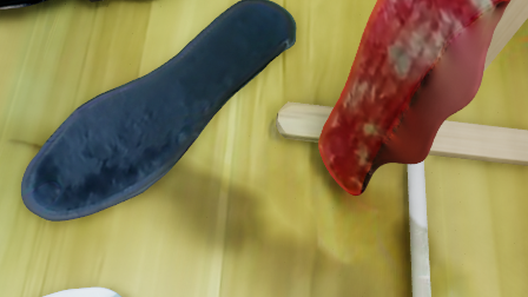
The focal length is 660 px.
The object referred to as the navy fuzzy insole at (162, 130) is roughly 255 mm long.
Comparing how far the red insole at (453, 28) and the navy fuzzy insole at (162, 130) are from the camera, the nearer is the red insole.
